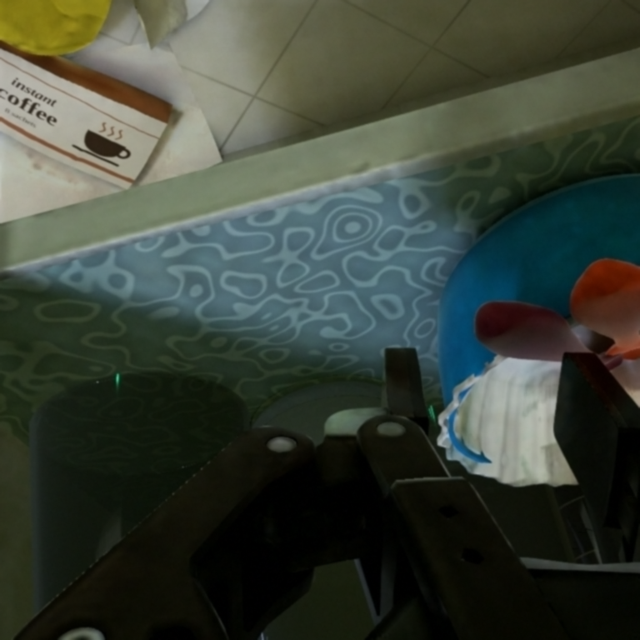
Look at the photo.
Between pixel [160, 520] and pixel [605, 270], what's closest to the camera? pixel [160, 520]
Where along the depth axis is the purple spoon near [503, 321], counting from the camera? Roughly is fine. 16cm
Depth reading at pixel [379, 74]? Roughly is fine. 63cm
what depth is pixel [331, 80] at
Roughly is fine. 62cm
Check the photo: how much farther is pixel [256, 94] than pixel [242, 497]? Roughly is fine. 52cm
